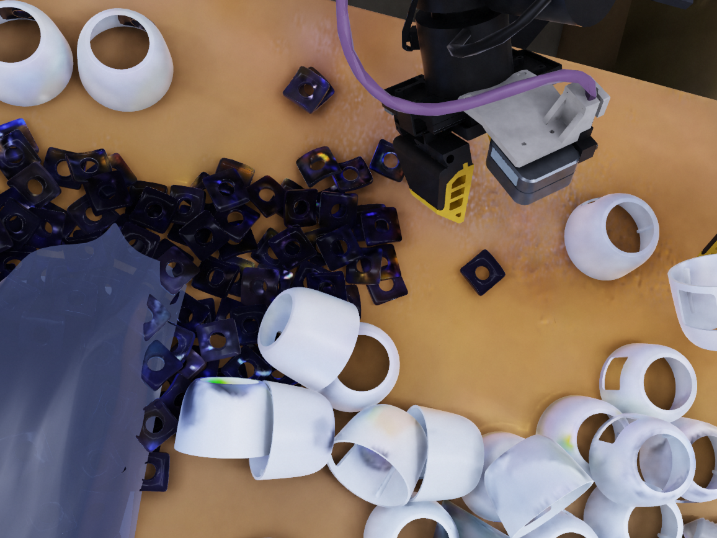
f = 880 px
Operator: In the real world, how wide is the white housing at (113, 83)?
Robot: The real-world width of the white housing at (113, 83) is close to 6.6 cm.
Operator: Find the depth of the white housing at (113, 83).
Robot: The white housing at (113, 83) lies at roughly 60.6 cm from the camera.
